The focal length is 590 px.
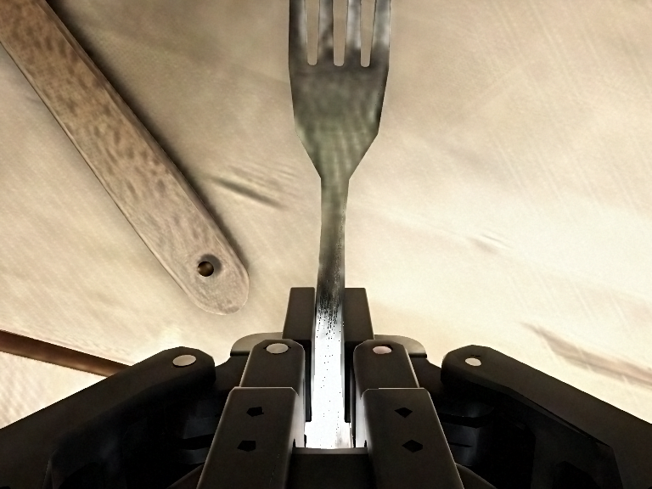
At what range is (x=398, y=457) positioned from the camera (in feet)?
0.279

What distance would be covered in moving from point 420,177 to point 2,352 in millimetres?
180

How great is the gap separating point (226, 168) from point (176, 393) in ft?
0.397

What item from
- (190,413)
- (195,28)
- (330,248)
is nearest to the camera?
(190,413)

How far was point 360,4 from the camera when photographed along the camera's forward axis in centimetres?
15.0

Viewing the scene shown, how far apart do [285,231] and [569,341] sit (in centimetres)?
12.5

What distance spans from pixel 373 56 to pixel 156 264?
12.3 centimetres

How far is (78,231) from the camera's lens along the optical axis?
22.7cm

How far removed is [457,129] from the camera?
0.714 feet

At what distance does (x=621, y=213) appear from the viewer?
22.8 centimetres

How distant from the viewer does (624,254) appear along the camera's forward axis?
23.3cm

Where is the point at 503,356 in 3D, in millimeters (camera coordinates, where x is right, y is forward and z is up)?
(36, 122, -23)

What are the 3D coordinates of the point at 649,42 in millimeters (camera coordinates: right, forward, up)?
(114, 210, 71)

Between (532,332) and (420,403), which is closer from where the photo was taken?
(420,403)

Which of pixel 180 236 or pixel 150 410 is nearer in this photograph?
pixel 150 410

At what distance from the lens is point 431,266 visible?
0.233 m

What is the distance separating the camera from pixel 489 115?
0.710ft

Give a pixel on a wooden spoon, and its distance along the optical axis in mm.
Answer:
(67,77), 202 mm
